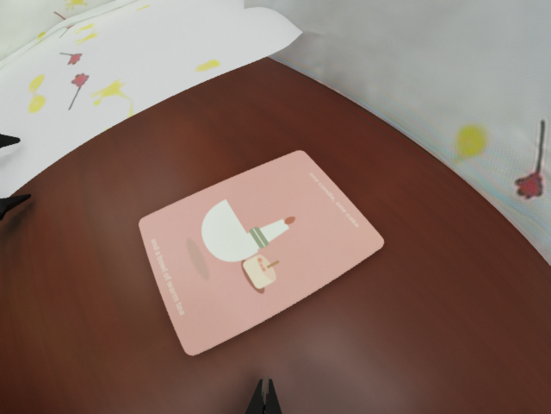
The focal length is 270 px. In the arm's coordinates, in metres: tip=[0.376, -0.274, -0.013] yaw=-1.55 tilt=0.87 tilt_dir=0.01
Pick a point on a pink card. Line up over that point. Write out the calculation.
Pink card: pixel (303, 222)
Where the gripper would land: (267, 373)
Offset right in the picture ≈ 0.022 m
Offset up in the picture ≈ 0.089 m
Picture right, in the arm's axes = (cos(yaw), sin(yaw)) = (cos(-1.55), sin(-1.55)) = (0.021, -1.000)
Picture up, in the arm's axes = (-sin(yaw), cos(yaw)) = (1.000, 0.021)
Move = offset right × picture right + offset up × picture up = 0.022 × (0.021, -1.000) + 0.089 × (1.000, 0.021) = (0.089, -0.020) m
Target = tip + move = (0.376, -0.274) + (0.089, -0.020) = (0.465, -0.294) m
Distance to move = √(0.089² + (-0.020)²) = 0.091 m
Lined up to begin with (within 0.02 m)? 0.091 ≥ 0.02, so no
